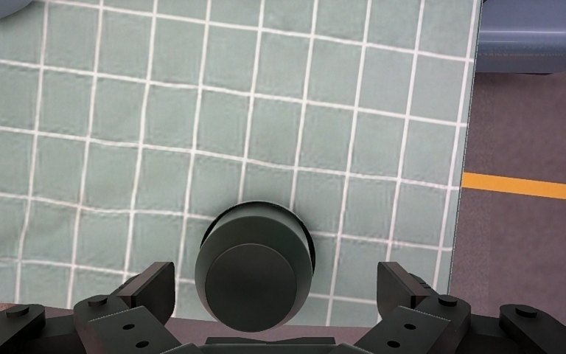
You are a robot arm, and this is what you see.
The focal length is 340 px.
Prompt: Need to know the nearer one: pixel column 517, row 15 or pixel column 511, row 328. Use a full sentence.
Response: When pixel column 517, row 15 and pixel column 511, row 328 are compared by distance to the camera, the closer is pixel column 511, row 328.

Prompt: Distance of pixel column 449, row 41 from camera < 320 mm? Write 1 for yes and 0 for no.
Response: 1

Prompt: Give the depth of pixel column 45, row 279 relative to the camera. (in millimetres) Use a full sentence.
Response: Measured from the camera, pixel column 45, row 279 is 254 mm away.

